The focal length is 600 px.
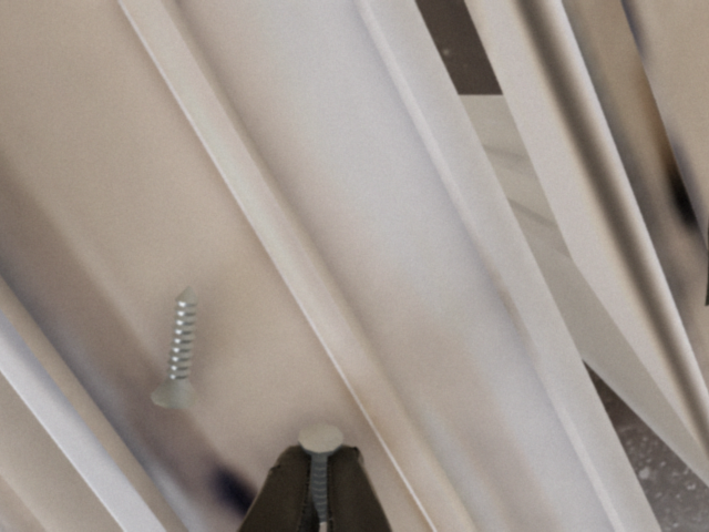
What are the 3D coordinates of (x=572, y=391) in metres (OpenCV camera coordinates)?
(0.037, 0.021, 0.104)

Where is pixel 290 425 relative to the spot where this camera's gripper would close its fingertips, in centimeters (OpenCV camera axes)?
(-0.6, -0.7, 0.4)

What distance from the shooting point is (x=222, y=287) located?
0.100 m

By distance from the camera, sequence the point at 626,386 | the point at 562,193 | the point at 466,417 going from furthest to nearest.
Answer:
the point at 626,386 > the point at 562,193 > the point at 466,417

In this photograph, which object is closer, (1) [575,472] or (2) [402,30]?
(2) [402,30]

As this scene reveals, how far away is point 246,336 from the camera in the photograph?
0.102m

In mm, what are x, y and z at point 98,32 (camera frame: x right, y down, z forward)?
(-38, -34, 88)

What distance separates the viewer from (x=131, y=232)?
0.316 feet

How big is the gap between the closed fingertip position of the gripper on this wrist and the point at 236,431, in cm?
1.7

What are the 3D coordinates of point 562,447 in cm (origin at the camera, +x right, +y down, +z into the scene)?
(3.8, 3.3, 11.1)

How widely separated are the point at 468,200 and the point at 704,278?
0.142 ft

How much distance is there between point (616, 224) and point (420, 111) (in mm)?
47

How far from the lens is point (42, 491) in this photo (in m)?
0.113

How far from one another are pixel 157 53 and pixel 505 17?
0.066 meters

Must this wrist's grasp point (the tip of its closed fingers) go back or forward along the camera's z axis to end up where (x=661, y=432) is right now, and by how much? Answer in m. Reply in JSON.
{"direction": "forward", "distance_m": 0.048}

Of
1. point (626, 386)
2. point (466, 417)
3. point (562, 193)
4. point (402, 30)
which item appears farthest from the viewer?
point (626, 386)

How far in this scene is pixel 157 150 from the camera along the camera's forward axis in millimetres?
93

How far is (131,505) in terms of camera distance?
0.349 feet

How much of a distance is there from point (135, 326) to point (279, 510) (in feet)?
0.134

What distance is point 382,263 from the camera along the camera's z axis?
10.0 cm

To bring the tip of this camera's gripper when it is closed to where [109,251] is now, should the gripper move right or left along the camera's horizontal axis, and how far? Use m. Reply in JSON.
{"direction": "left", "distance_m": 0.034}

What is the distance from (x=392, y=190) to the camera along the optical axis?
96mm

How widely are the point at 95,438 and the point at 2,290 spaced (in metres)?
0.029

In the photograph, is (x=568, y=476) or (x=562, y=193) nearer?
(x=568, y=476)

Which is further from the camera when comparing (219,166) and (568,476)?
(568,476)

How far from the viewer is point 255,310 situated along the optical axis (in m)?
0.101
